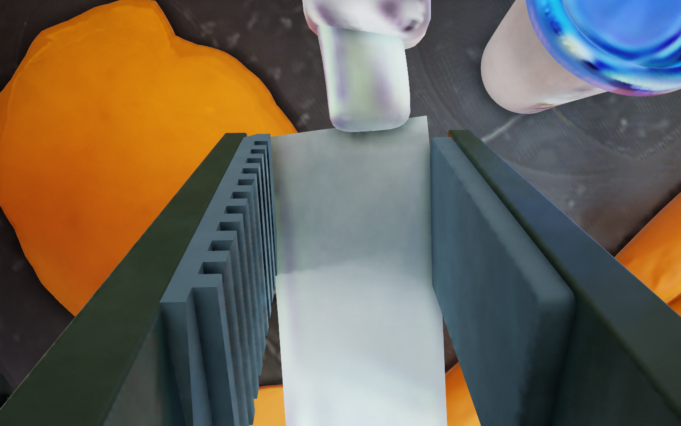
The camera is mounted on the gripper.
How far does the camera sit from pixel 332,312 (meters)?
0.086 meters.
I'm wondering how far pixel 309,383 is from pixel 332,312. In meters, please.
0.013 meters.
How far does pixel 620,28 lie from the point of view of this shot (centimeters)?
16.8 centimeters.
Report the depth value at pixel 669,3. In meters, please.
0.169 meters.
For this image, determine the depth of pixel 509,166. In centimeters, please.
6.6 centimeters.
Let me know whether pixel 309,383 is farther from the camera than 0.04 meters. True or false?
True.
